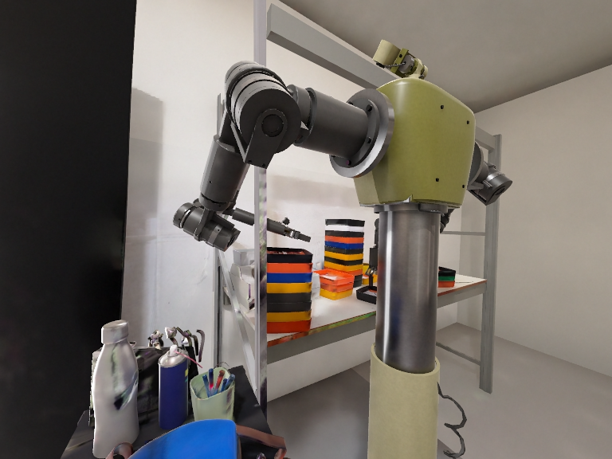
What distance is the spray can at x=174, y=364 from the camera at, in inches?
17.7 inches.
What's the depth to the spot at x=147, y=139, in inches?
45.3 inches.
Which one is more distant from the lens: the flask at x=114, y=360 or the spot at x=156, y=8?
The spot at x=156, y=8.
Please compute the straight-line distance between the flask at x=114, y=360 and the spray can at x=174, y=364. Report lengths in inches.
4.0 inches.
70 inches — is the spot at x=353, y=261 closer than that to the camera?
Yes.
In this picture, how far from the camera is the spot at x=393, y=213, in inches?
19.7 inches.
